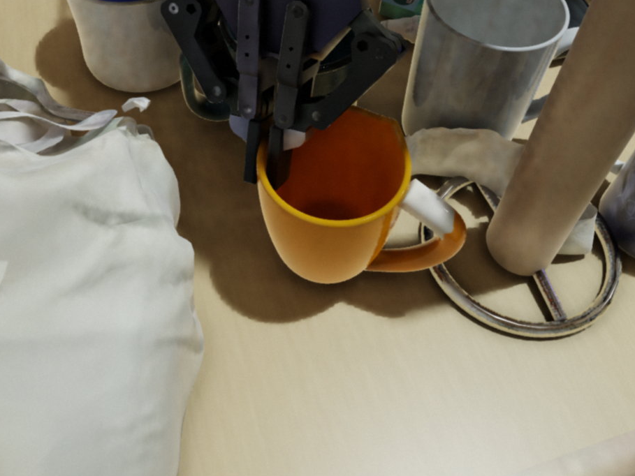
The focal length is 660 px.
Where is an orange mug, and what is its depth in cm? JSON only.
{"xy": [358, 212], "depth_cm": 43.6}
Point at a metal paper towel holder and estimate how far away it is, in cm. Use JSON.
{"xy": [614, 256], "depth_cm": 44.2}
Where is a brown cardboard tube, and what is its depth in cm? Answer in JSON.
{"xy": [593, 135], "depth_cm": 32.1}
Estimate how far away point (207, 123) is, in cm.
49.8
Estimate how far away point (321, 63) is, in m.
0.52
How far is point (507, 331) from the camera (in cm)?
40.8
